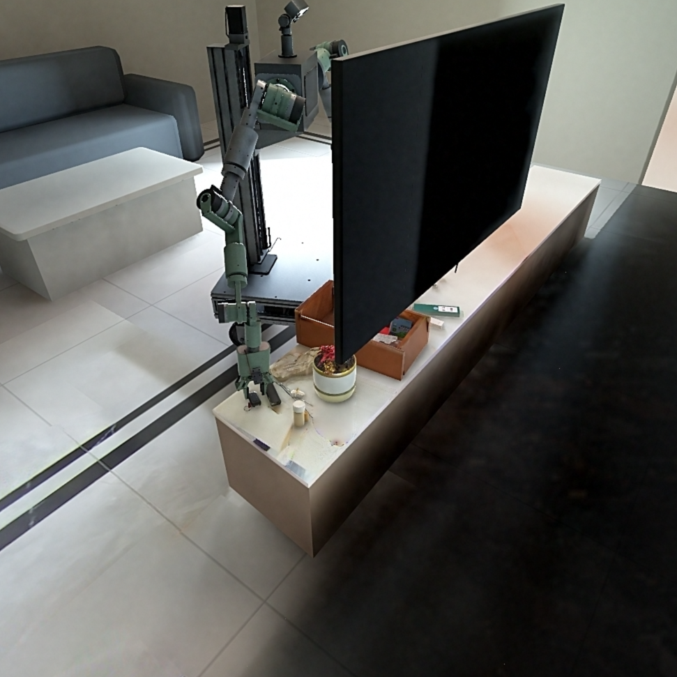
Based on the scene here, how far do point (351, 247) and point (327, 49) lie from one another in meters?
1.509

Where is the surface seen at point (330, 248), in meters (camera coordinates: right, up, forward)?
(-0.038, 0.443, 2.583)

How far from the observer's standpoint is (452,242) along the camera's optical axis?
152.3cm

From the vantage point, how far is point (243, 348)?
156.4 cm

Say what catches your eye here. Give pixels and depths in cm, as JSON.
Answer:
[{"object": "wooden drawer", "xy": [386, 359], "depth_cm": 176.9}, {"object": "beige cloth", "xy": [294, 366], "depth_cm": 182.5}]

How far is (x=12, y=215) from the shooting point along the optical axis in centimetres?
273.6

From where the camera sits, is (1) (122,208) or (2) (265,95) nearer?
(2) (265,95)

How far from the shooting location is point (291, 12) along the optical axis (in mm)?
1738

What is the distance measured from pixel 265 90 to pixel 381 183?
697 millimetres

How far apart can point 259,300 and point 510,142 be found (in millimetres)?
1170

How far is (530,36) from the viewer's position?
4.694 ft

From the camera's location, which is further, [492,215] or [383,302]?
[492,215]

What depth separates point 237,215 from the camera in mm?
1539

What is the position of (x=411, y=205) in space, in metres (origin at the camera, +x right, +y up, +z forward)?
(0.170, 0.312, 1.226)

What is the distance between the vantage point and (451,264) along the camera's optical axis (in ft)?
5.182

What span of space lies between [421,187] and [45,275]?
2.352m

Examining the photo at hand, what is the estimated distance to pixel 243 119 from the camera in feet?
5.084

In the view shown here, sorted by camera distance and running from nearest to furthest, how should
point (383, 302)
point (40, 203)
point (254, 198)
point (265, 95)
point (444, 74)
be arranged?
1. point (444, 74)
2. point (383, 302)
3. point (265, 95)
4. point (254, 198)
5. point (40, 203)
